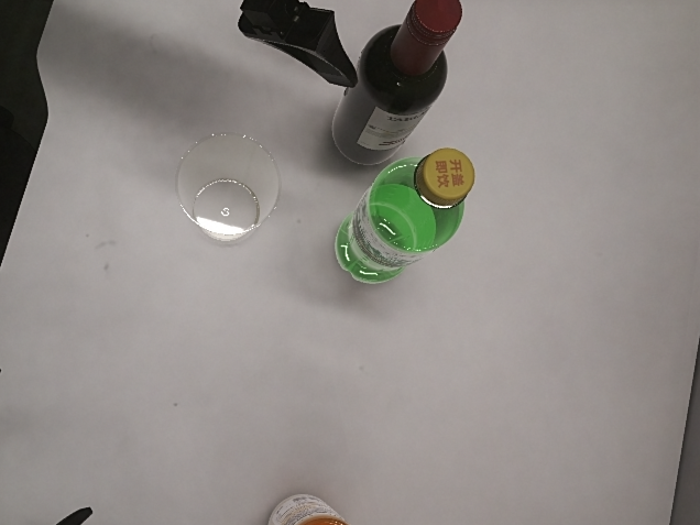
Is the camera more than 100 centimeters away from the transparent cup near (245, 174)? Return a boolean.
false
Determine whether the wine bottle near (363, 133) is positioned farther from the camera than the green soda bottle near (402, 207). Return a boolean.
true
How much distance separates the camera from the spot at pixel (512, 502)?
Approximately 70.8 centimeters.
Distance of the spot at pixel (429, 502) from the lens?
The depth is 69.7 centimeters.
